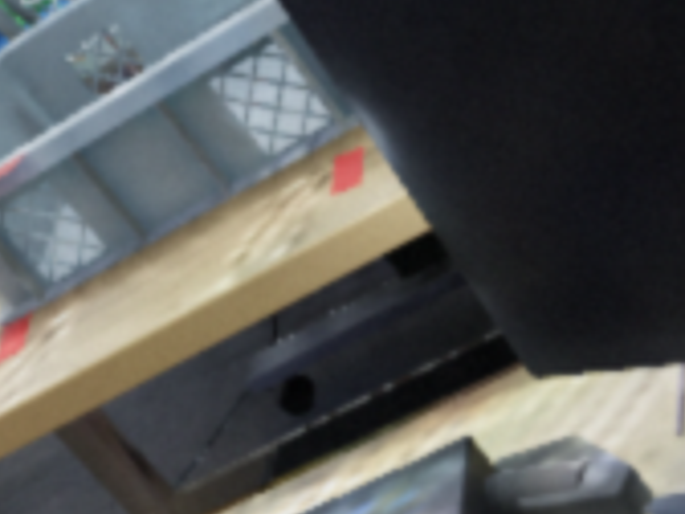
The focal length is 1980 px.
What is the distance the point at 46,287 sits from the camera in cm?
153.7

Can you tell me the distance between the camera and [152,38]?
1707 millimetres

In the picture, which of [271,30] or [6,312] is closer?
[271,30]

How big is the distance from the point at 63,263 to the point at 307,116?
9.25 inches

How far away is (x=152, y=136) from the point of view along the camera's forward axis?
1.45 m

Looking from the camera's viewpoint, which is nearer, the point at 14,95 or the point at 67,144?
the point at 67,144

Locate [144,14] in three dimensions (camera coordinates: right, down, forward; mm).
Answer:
(-169, -206, 1696)

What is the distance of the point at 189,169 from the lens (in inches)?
57.72

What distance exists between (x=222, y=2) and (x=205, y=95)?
0.27 meters

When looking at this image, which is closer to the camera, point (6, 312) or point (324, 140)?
point (324, 140)

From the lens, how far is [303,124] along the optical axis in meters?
1.44

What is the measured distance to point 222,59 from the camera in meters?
1.39

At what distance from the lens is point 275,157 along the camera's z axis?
1.46 metres

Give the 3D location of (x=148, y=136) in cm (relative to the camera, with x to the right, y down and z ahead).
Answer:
(-14.2, -8.8, 145.3)

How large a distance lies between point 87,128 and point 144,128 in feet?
0.14

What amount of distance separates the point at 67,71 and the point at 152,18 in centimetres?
9.5

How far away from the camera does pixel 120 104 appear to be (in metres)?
1.42
